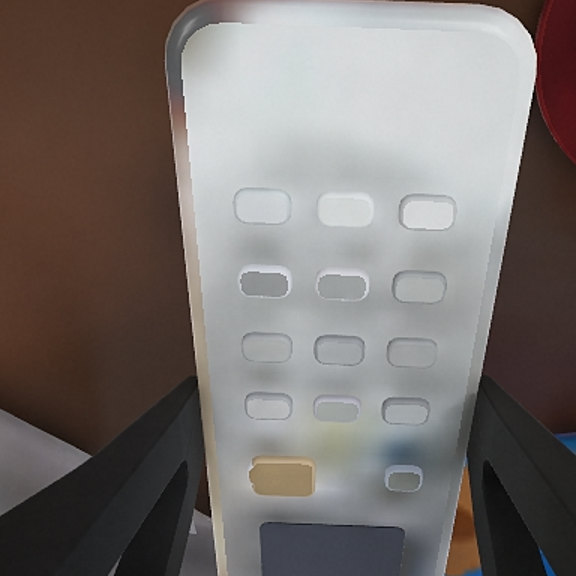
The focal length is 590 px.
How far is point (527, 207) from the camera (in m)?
0.18
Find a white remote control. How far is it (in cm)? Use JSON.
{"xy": [351, 440], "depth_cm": 10.7}
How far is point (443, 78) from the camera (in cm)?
7.7
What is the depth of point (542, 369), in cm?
21.0
